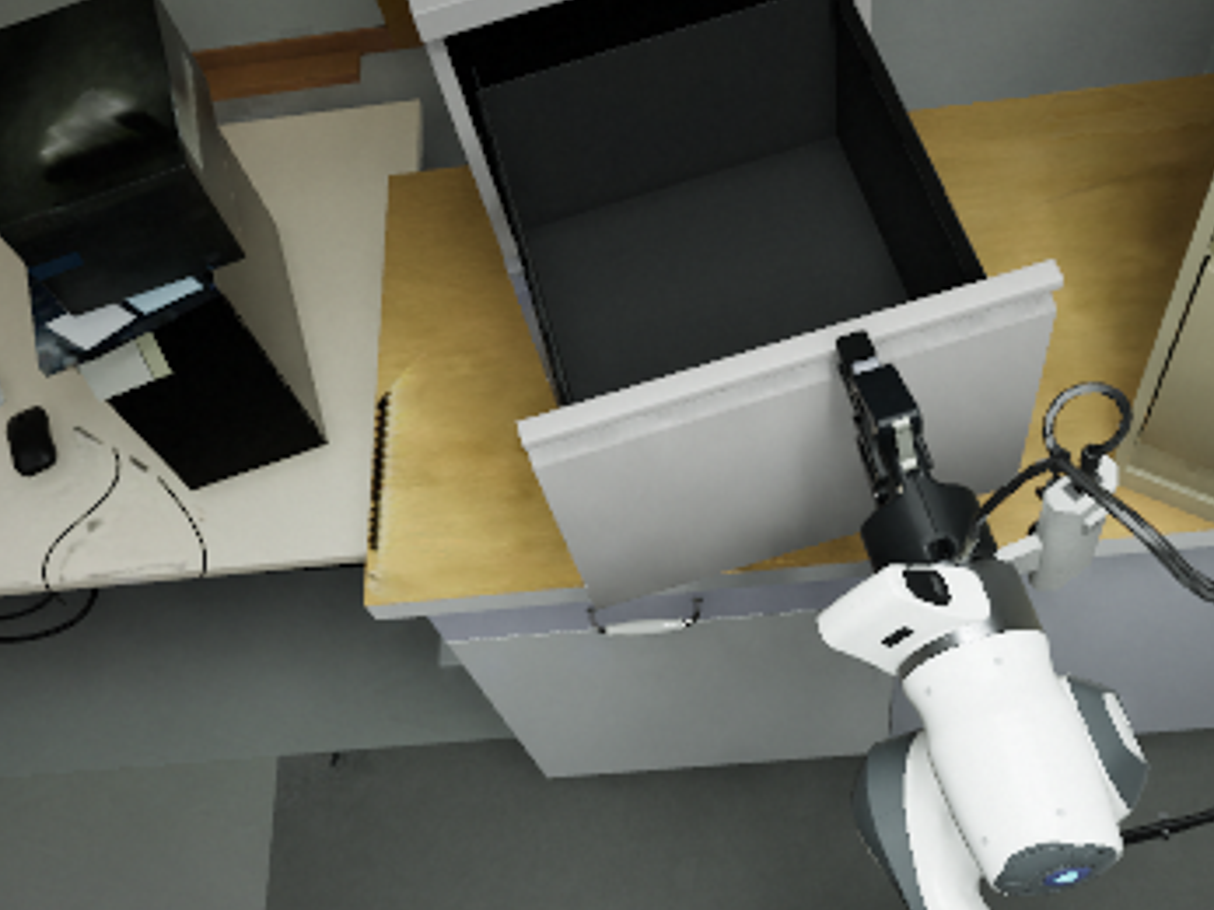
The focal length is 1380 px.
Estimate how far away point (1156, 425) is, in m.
1.39
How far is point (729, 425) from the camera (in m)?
0.97
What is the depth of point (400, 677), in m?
2.56
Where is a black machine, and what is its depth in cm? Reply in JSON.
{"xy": [134, 180], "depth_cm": 142.4}
